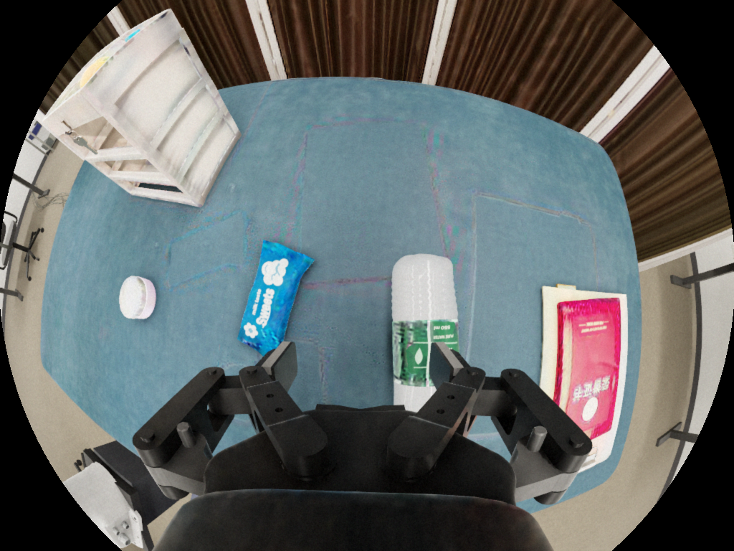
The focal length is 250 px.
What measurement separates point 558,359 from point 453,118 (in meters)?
0.39

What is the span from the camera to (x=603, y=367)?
0.24 meters

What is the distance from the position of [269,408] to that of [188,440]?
3.1 cm

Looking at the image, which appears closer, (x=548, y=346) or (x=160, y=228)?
(x=548, y=346)

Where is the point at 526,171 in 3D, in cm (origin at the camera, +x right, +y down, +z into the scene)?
(24.8, -16.2, 31.8)

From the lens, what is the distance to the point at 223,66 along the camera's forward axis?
59.1 centimetres

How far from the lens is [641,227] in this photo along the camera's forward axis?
482 millimetres

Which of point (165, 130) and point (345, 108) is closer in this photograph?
point (165, 130)

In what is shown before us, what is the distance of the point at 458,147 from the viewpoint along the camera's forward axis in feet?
1.06

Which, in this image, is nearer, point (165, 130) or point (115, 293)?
point (165, 130)

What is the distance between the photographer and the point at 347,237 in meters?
0.29

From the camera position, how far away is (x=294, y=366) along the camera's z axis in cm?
13.8

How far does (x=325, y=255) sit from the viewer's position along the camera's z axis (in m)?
0.29

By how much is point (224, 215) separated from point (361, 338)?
0.24 m

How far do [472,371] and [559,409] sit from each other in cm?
4.1

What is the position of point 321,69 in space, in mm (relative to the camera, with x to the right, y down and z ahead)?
(-161, -727, 683)

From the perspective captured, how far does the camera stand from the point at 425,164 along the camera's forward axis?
1.033 ft
